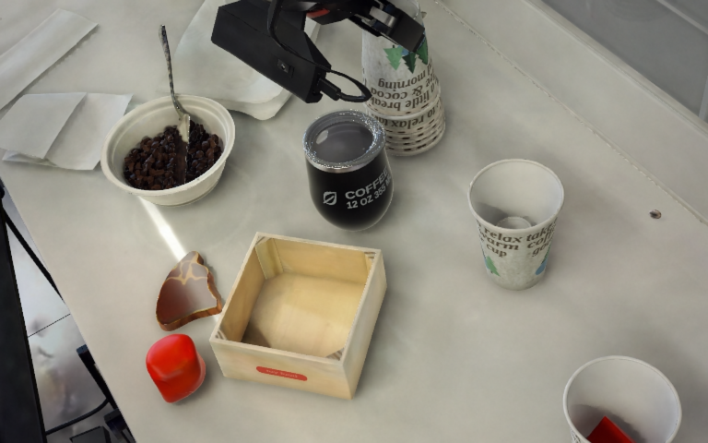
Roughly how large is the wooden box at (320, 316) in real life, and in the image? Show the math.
Real size ≈ 14.5 cm
Endpoints: (226, 299), (374, 326)
Size in the image = √((374 − 226)² + (326 − 299)²) = 150 px
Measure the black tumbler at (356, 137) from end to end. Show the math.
Real size ≈ 8.5 cm
Endpoints: (303, 137), (386, 137)
Size in the image = 386 − 303 = 83 px
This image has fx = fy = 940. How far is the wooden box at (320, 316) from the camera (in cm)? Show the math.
Depth = focal length × real size / size in the image = 940 × 14.5 / 150 = 90.9 cm
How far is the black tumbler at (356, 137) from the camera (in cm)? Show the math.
Depth = focal length × real size / size in the image = 940 × 8.5 / 83 = 96.3 cm
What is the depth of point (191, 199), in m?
1.064
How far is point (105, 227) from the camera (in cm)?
107.3
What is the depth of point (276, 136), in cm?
112.9
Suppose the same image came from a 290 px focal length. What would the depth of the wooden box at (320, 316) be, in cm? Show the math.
Depth = focal length × real size / size in the image = 290 × 14.5 / 150 = 28.0 cm
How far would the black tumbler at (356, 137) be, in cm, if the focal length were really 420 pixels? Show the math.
Depth = focal length × real size / size in the image = 420 × 8.5 / 83 = 43.0 cm
